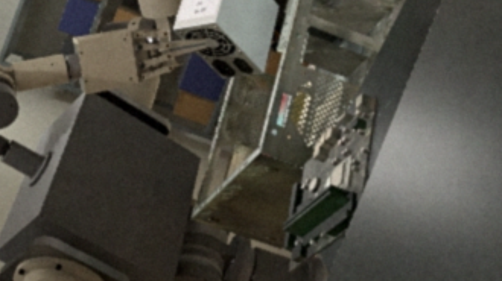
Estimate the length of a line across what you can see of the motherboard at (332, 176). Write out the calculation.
True span ≈ 22.4 cm
Edge pixels: (296, 268), (366, 94)
Span in pixels = sqrt((366 - 296)^2 + (268 - 94)^2) = 188 px
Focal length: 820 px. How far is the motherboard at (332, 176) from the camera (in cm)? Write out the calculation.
Depth = focal length * true span / span in pixels = 820 * 22.4 / 188 = 97.7 cm
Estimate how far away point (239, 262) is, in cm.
154.4
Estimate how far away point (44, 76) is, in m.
1.187
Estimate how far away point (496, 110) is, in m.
0.479
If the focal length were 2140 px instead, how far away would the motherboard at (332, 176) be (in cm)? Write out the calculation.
Depth = focal length * true span / span in pixels = 2140 * 22.4 / 188 = 255.0 cm
